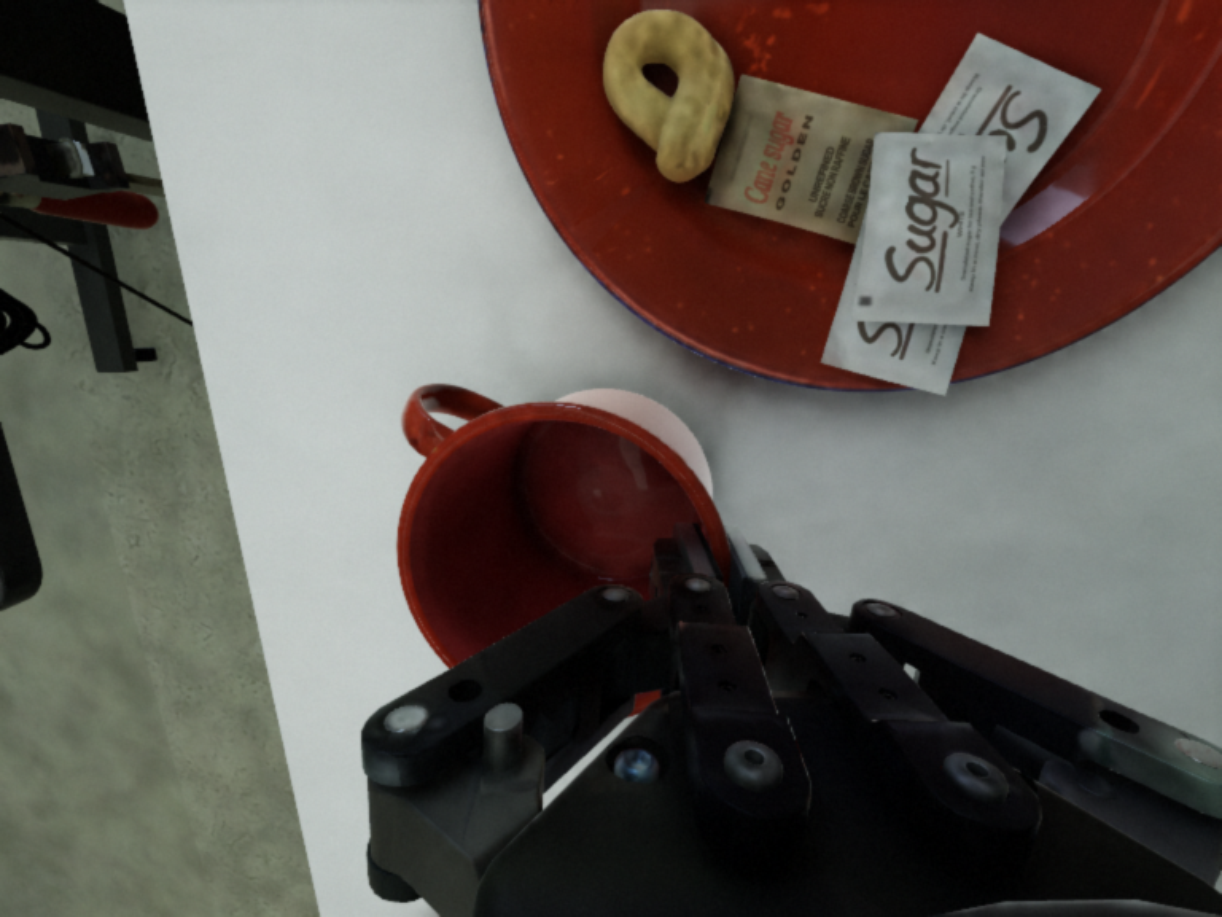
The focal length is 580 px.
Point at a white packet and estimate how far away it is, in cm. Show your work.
Location: (923, 242)
Endpoints: (920, 322), (939, 133)
Apparent span = sqrt((939 - 920)**2 + (322 - 133)**2) = 190 px
Actual span ~ 6.2 cm
Distance from the camera = focal length * actual span / apparent span = 580 * 6.2 / 190 = 18.9 cm
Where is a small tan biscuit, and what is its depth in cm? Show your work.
Location: (680, 140)
Endpoints: (624, 20), (717, 144)
Apparent span = sqrt((717 - 624)**2 + (144 - 20)**2) = 155 px
Actual span ~ 4.8 cm
Distance from the camera = focal length * actual span / apparent span = 580 * 4.8 / 155 = 18.0 cm
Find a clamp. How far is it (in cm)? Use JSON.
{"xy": [66, 175], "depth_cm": 27.4}
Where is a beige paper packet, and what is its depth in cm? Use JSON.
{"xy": [831, 150], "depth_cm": 19.7}
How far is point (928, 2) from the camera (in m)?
0.185
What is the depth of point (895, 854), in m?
0.066
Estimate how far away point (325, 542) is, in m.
0.272
